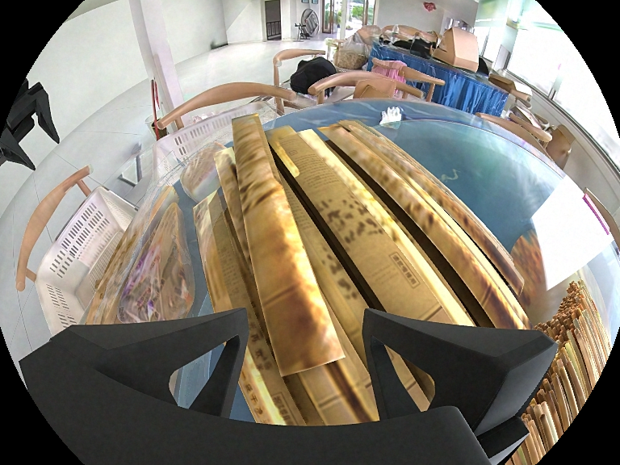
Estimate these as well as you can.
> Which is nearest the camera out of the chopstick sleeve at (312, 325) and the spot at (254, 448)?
the spot at (254, 448)
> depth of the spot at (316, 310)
11.0cm
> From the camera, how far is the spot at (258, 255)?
12.8cm
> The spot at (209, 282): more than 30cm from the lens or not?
no
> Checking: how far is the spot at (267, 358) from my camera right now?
12.1cm
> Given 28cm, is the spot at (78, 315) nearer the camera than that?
no
